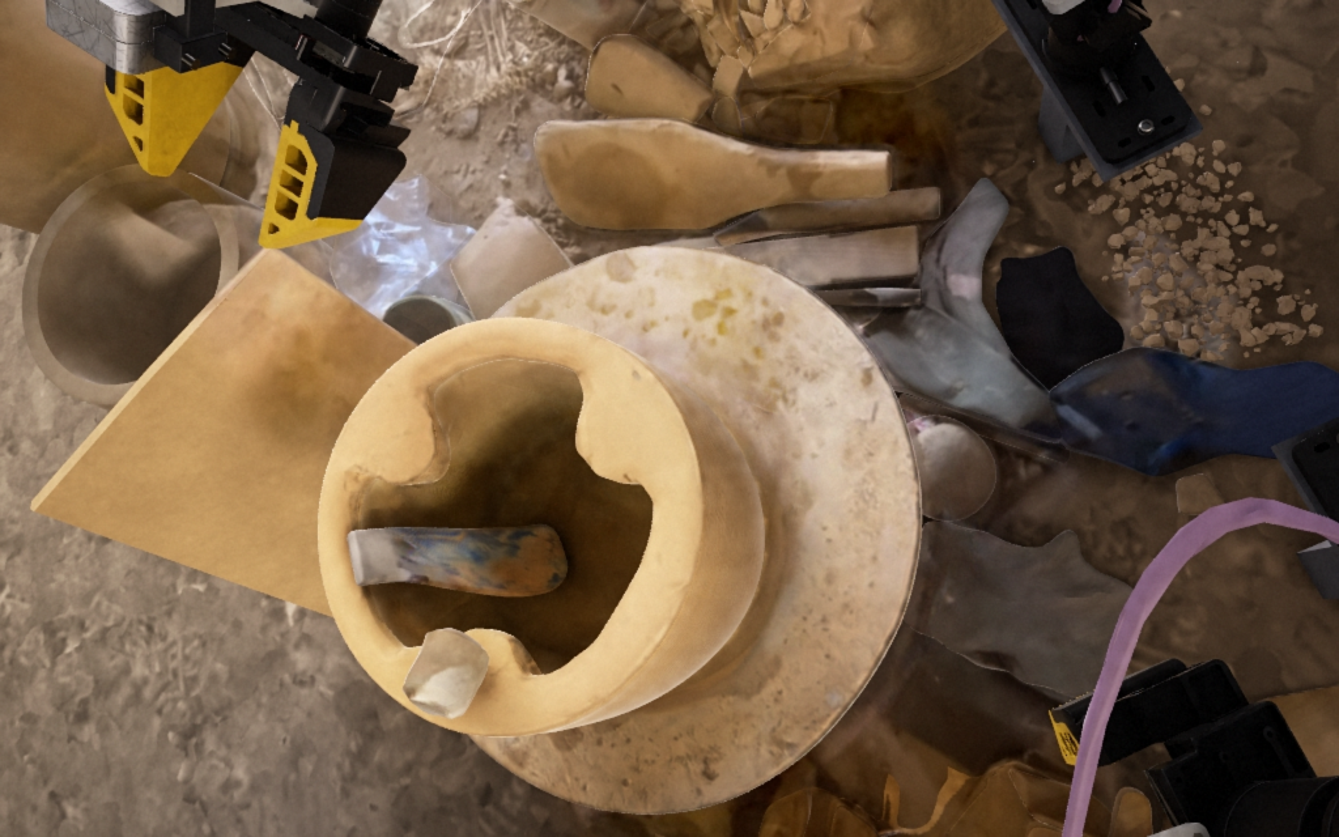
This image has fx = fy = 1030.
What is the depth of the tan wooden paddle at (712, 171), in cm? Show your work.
Real size ~ 9.8 cm
Endpoints: (712, 129), (712, 226)
Size in the image = 226 - 129 = 97 px
Distance from the camera = focal length * real size / size in the image = 1030 * 9.8 / 97 = 104.1 cm
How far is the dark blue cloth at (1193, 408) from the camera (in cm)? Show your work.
Real size ~ 9.7 cm
Endpoints: (1193, 357), (1193, 465)
Size in the image = 465 - 357 = 108 px
Distance from the camera = focal length * real size / size in the image = 1030 * 9.7 / 108 = 92.5 cm
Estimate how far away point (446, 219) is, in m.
1.18
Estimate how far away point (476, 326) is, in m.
0.70
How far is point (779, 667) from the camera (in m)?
0.79
